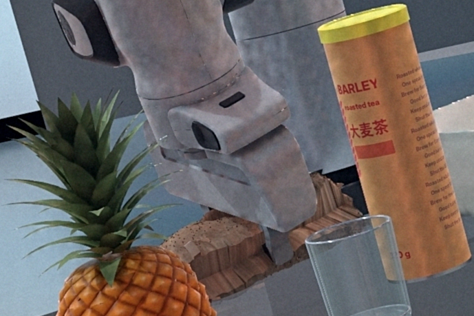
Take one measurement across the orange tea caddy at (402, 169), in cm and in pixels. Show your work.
True size ~ 20.4 cm
Edge pixels: (360, 12), (431, 278)
Apparent size = sqrt((431 - 360)**2 + (278 - 12)**2) = 275 px
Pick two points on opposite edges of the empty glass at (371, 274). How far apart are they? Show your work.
True size ~ 5.8 cm
Edge pixels: (320, 287), (401, 267)
Apparent size = sqrt((401 - 320)**2 + (287 - 267)**2) = 83 px
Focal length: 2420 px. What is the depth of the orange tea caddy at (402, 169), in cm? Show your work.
Distance from the camera = focal length * true size / apparent size = 2420 * 20.4 / 275 = 179.5 cm
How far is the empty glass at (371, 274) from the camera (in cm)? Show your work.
Distance from the camera = focal length * true size / apparent size = 2420 * 5.8 / 83 = 169.1 cm
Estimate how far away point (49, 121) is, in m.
1.497
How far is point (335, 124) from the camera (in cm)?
230.3
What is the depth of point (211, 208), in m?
2.005
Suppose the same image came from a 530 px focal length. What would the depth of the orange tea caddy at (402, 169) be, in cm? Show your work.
Distance from the camera = focal length * true size / apparent size = 530 * 20.4 / 275 = 39.3 cm
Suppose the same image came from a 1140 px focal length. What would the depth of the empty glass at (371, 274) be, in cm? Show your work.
Distance from the camera = focal length * true size / apparent size = 1140 * 5.8 / 83 = 79.7 cm
